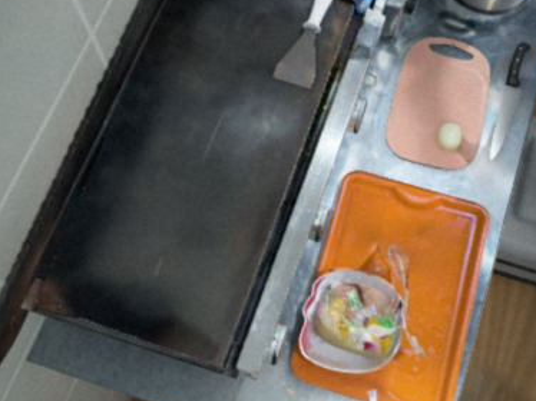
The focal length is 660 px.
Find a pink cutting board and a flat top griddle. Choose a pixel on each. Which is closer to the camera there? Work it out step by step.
Pink cutting board: at (459, 93), depth ≈ 155.7 cm
Flat top griddle: at (197, 254), depth ≈ 116.4 cm
Comparison: 116.4 < 155.7
Answer: flat top griddle
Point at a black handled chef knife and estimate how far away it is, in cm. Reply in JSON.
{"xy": [498, 142], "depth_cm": 152.4}
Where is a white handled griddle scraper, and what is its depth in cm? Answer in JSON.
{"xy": [303, 66], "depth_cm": 129.0}
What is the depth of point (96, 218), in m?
1.174
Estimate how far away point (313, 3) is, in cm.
134.7
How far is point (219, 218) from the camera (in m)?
1.188
